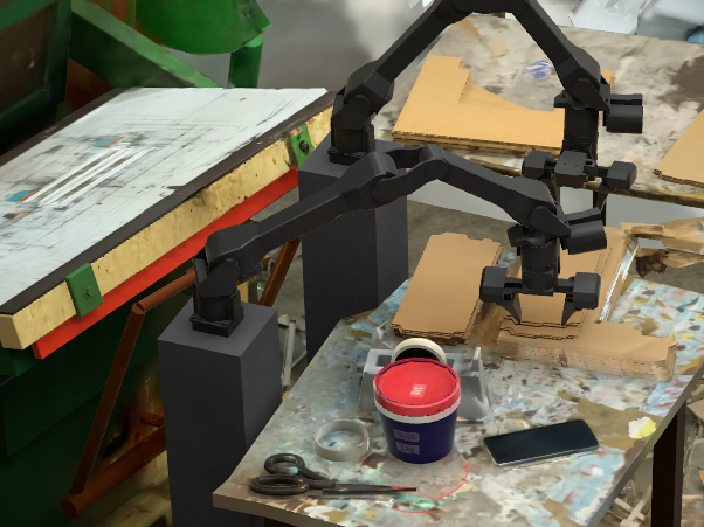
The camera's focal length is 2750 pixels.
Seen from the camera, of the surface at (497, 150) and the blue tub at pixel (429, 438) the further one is the surface at (497, 150).
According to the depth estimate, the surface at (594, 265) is 4.55 m from the camera.
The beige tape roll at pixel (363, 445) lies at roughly 4.19 m from the camera.
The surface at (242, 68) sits 5.41 m from the camera.
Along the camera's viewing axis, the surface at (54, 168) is 4.91 m out.
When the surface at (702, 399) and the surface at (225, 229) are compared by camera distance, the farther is the surface at (702, 399).
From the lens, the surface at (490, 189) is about 4.17 m away.
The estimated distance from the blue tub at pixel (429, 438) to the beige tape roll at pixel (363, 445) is 0.11 m.
